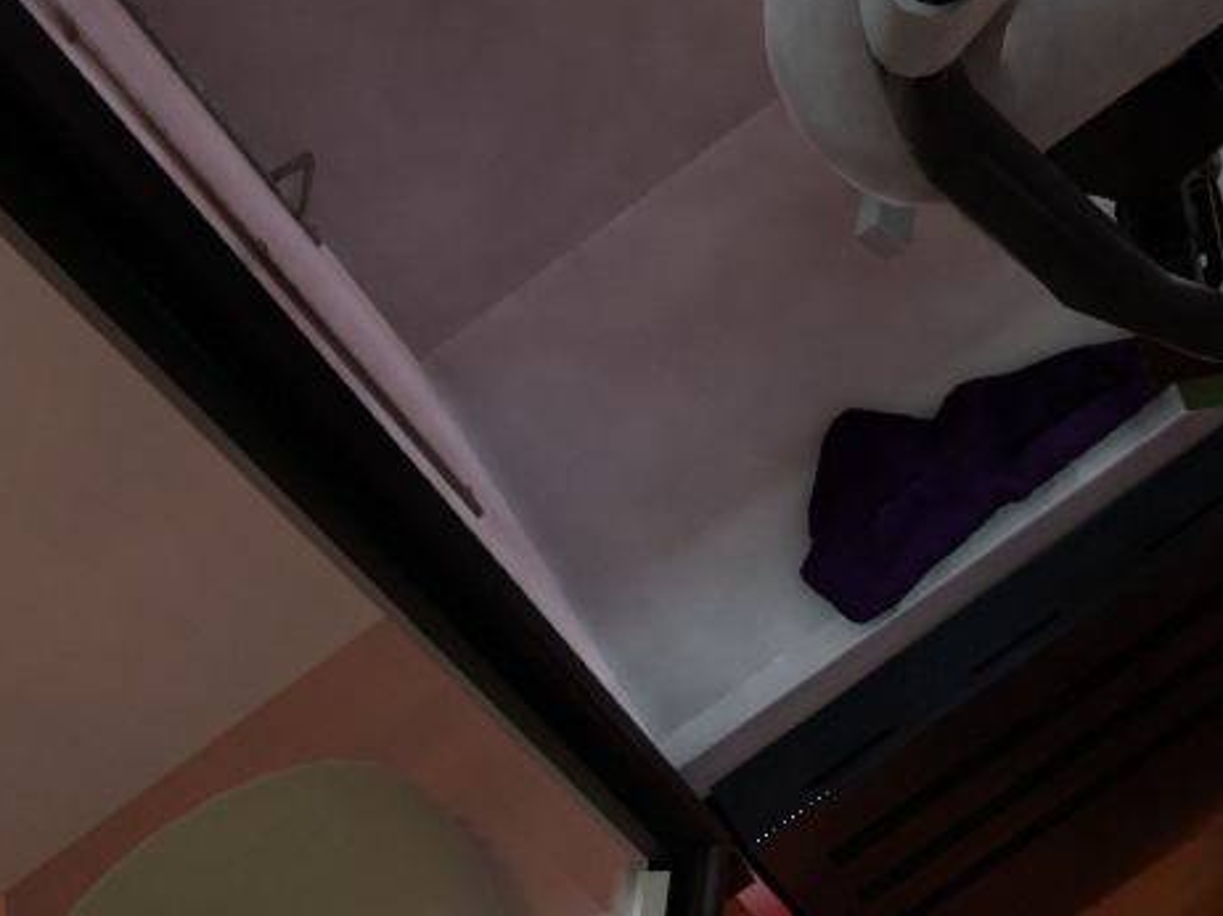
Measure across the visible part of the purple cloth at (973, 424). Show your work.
True size ≈ 19.4 cm
Endpoints: (802, 562), (1068, 349)
Size in pixels = √((1068 - 802)² + (562 - 349)²) = 341 px
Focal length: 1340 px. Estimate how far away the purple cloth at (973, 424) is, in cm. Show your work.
Distance = focal length · true size / size in pixels = 1340 · 19.4 / 341 = 76.2 cm
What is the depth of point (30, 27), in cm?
34.7
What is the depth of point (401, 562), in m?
0.49
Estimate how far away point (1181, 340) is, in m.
0.37
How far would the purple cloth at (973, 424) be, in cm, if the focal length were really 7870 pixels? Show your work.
Distance = focal length · true size / size in pixels = 7870 · 19.4 / 341 = 447.7 cm
